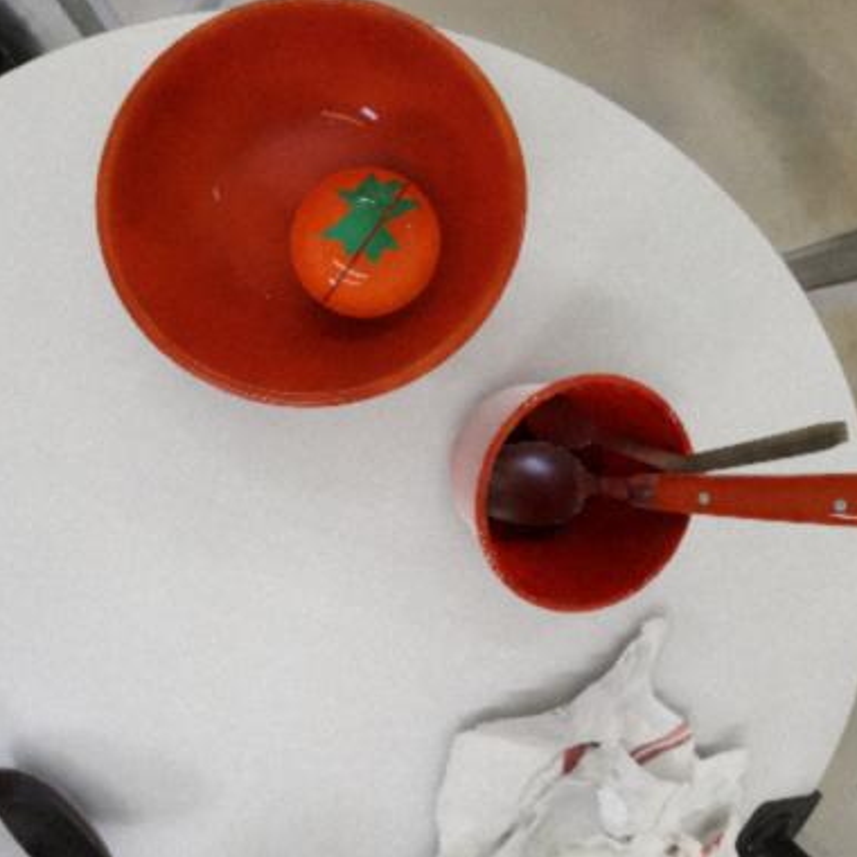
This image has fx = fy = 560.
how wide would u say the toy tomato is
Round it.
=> That'd be about 6 centimetres.
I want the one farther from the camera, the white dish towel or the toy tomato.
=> The white dish towel is the farther one.
